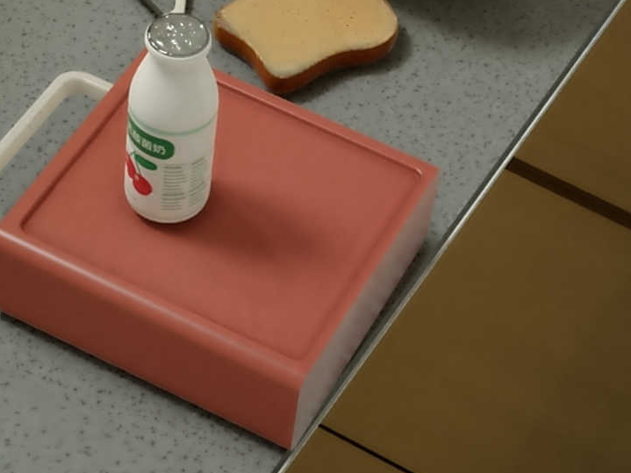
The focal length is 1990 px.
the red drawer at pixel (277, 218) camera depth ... 121.3 cm
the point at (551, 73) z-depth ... 141.9 cm
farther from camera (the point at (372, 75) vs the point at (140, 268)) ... the point at (372, 75)
